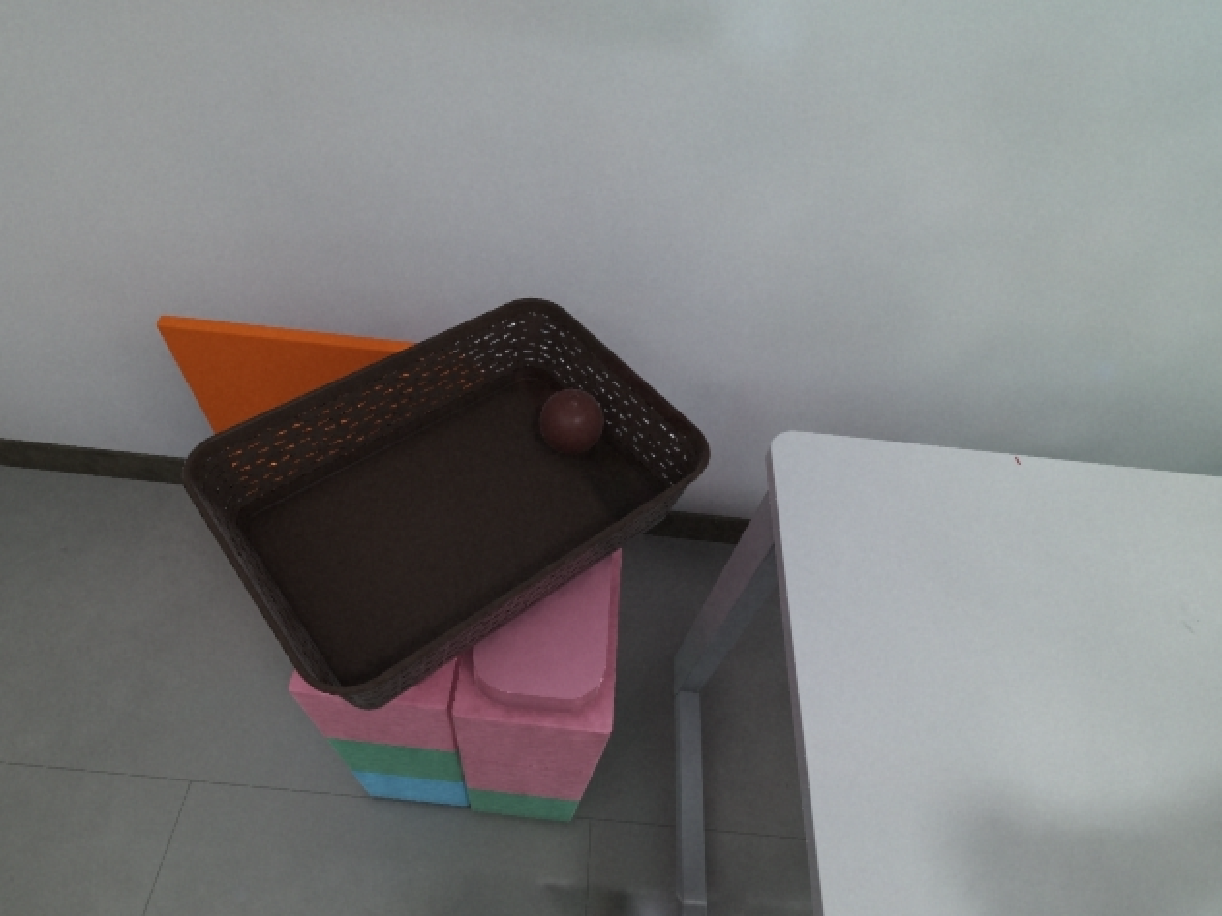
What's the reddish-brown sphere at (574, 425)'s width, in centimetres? around 6.9 cm
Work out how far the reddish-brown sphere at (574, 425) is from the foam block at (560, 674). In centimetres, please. around 26.7 cm
